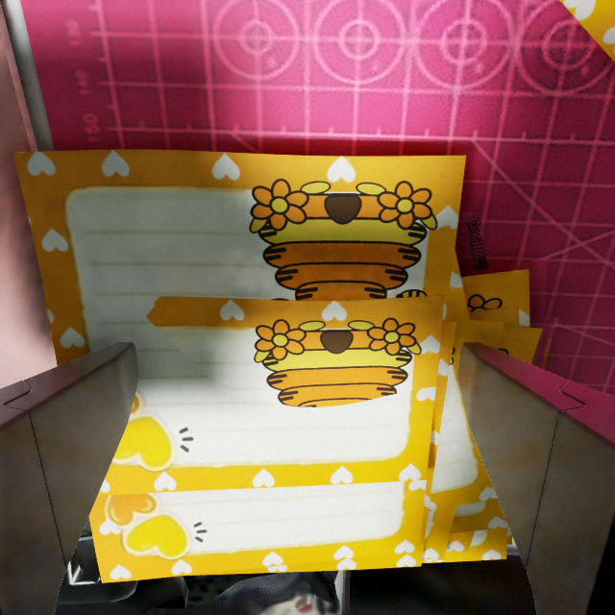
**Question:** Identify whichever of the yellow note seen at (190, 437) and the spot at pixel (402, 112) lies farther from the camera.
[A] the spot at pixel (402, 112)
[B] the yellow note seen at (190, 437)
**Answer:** B

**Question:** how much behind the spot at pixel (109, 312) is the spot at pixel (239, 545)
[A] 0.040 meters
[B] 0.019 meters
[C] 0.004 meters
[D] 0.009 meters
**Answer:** A

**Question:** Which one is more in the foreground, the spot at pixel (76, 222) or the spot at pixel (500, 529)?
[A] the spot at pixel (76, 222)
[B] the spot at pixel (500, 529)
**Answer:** A

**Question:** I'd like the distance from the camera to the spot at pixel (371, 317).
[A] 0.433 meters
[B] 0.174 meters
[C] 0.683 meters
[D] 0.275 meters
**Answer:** B

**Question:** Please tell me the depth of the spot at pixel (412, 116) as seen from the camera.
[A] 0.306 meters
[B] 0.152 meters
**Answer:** B

